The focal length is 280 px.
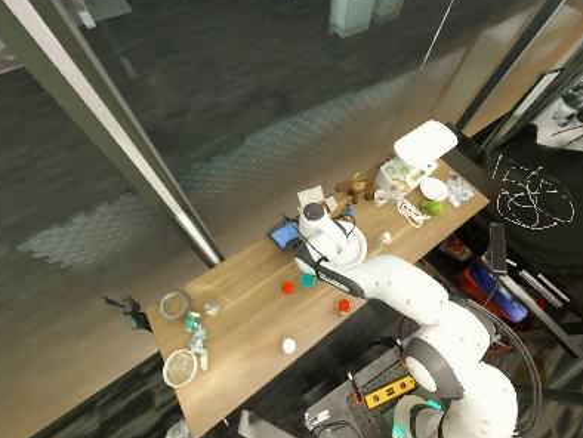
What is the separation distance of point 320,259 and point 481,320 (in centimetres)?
38.6

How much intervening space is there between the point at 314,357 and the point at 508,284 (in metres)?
1.44

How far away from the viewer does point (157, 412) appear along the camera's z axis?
6.345 ft

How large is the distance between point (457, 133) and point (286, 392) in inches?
76.61

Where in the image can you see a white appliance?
[420, 162]

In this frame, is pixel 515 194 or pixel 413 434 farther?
pixel 515 194

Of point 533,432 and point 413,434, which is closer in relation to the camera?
point 413,434

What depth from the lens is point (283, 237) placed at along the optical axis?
3.775 ft

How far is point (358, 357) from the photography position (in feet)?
6.58

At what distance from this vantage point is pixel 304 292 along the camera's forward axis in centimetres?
115.4

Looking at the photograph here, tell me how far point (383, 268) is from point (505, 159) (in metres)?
1.41

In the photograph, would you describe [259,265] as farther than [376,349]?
No

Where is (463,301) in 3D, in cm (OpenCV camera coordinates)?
(38.1, 17.0, 64.1)

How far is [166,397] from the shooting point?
196.2cm

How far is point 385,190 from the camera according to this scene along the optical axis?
1.26 m

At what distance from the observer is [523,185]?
1464mm

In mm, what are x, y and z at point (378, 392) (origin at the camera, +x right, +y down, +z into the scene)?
(316, 606, 1107)

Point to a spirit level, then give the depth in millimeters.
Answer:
[395, 385], 1114 millimeters

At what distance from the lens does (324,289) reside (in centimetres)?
115.8
